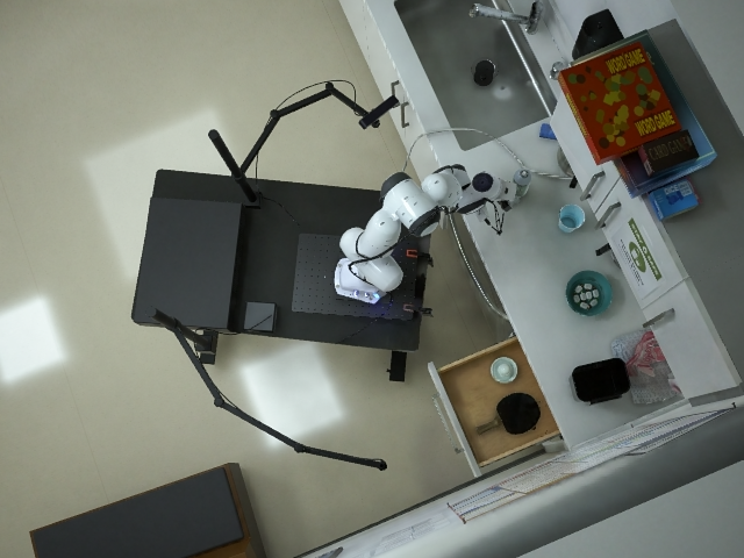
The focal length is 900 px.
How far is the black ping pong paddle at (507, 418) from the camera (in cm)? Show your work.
True size ≈ 14.3 cm
Edges: (507, 395), (508, 433)
Size in the image = √((508 − 507)² + (433 − 395)²) = 38 px
Distance = focal length × true size / size in the image = 900 × 14.3 / 38 = 338.7 cm
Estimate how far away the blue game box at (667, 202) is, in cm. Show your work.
True size ≈ 10.7 cm
Edges: (653, 208), (692, 192)
Size in the image = √((692 − 653)² + (208 − 192)²) = 42 px
Distance = focal length × true size / size in the image = 900 × 10.7 / 42 = 229.3 cm
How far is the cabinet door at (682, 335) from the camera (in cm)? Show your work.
True size ≈ 30.6 cm
Edges: (662, 294), (711, 392)
Size in the image = √((711 − 662)² + (392 − 294)²) = 110 px
Distance = focal length × true size / size in the image = 900 × 30.6 / 110 = 250.4 cm
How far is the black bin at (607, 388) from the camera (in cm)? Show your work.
True size ≈ 20.3 cm
Edges: (570, 389), (628, 375)
Size in the image = √((628 − 570)² + (389 − 375)²) = 60 px
Distance = focal length × true size / size in the image = 900 × 20.3 / 60 = 304.5 cm
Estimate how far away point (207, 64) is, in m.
4.535
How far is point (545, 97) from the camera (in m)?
3.616
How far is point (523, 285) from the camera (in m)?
3.341
